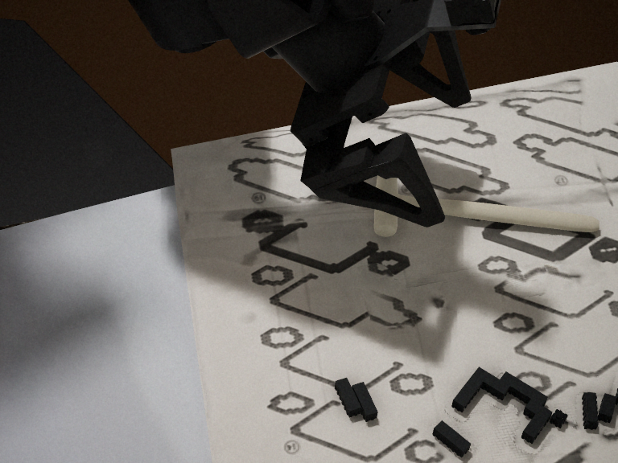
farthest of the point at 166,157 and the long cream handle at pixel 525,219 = The point at 166,157
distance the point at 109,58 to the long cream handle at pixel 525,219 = 49 inches
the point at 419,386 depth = 33 inches
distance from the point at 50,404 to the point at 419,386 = 9 inches
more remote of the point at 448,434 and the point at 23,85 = The point at 23,85
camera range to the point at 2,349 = 33 inches
